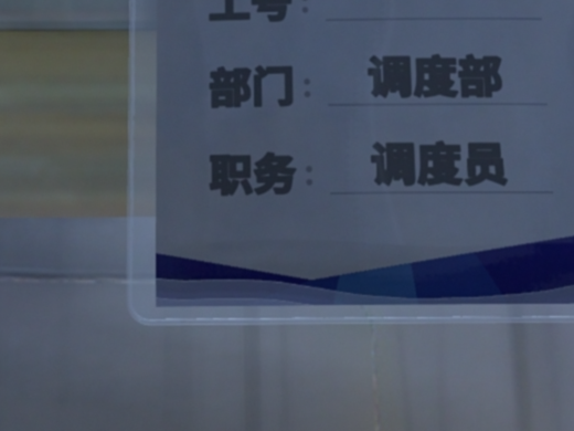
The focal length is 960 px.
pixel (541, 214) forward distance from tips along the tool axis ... 21 mm
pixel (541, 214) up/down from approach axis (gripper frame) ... 11 mm up
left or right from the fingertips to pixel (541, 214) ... right
